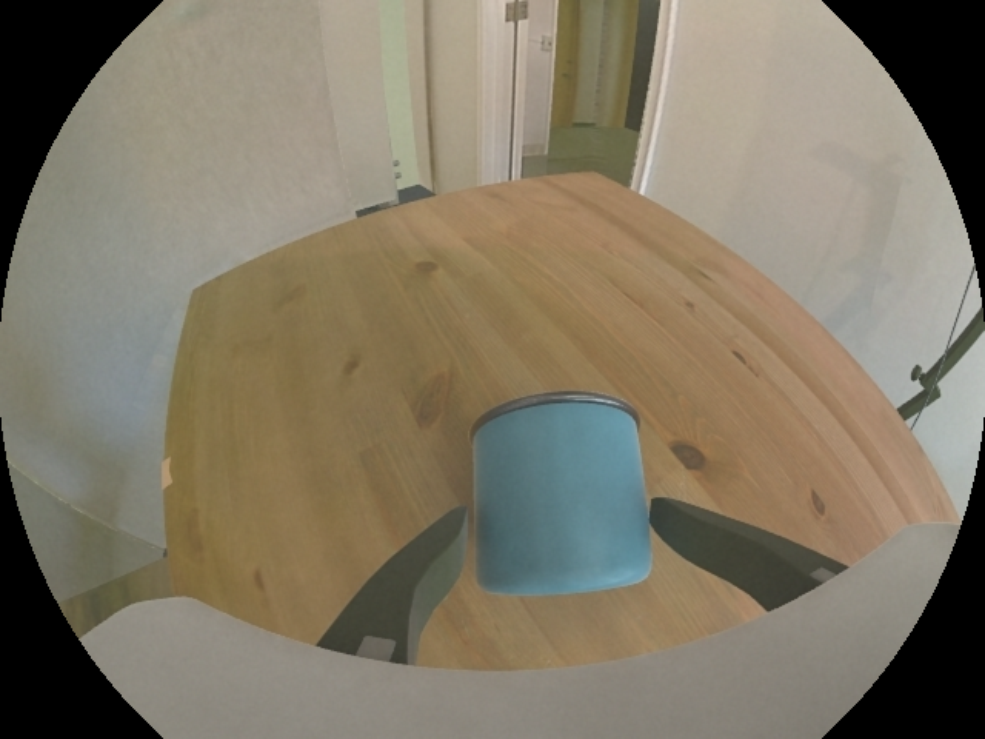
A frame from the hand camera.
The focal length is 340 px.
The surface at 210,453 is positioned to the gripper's left.
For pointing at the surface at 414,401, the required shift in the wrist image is up.
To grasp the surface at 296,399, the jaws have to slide left.
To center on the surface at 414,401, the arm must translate left.
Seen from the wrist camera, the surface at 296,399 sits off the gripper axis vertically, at 44 millimeters up.
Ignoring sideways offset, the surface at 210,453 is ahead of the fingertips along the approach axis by 68 millimeters.
